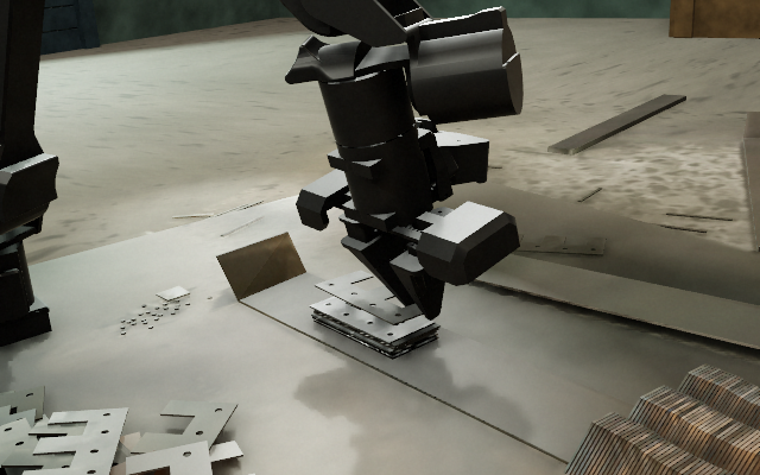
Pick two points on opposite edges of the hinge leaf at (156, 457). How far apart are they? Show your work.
Physical span ≈ 5.2 cm
Endpoints: (125, 457), (210, 457)
Span in pixels = 210 - 125 = 85 px
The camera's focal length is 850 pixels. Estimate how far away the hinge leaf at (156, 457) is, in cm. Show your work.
Distance = focal length × physical span / span in pixels = 850 × 5.2 / 85 = 52.0 cm
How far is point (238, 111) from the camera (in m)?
1.729
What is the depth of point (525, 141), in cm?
132.4
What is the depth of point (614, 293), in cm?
72.4
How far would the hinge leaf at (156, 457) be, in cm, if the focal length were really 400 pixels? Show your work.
Distance = focal length × physical span / span in pixels = 400 × 5.2 / 85 = 24.5 cm
